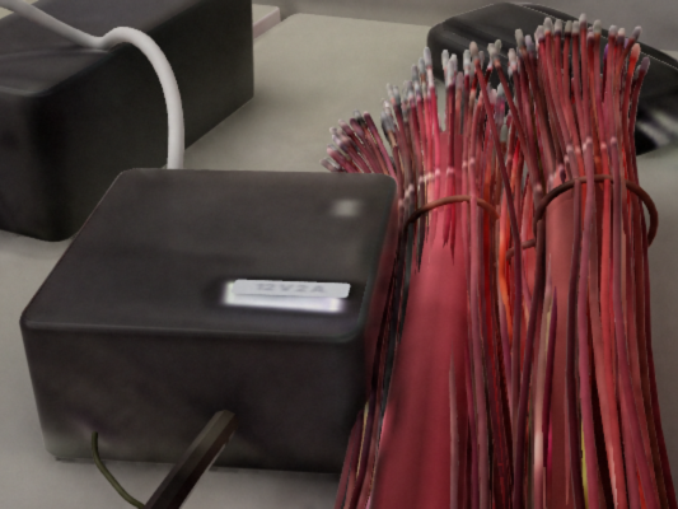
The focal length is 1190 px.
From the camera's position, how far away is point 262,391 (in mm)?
244

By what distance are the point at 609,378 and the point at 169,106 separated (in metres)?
0.168

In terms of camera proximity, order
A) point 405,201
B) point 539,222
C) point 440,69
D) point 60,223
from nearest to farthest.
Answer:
point 539,222
point 405,201
point 60,223
point 440,69

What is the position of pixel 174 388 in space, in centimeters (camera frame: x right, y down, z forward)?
(-3.4, 2.8, 24.7)

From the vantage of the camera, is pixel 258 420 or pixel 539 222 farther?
pixel 539 222

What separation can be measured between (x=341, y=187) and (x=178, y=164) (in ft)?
0.161

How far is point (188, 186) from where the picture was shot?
300 mm

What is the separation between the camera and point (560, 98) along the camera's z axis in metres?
0.299

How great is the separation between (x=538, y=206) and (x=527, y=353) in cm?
5.8

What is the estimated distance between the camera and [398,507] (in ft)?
0.640

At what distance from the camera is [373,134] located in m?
0.354

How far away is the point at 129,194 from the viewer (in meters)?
0.297

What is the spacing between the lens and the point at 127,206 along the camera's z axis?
0.291m

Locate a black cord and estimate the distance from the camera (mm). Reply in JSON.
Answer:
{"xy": [174, 495], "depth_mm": 211}

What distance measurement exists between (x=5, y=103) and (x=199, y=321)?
0.125m

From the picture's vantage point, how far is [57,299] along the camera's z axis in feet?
0.831

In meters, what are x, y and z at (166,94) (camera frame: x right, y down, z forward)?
(-0.048, -0.044, 0.325)

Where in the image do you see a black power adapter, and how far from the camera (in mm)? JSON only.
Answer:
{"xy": [115, 317], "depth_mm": 246}
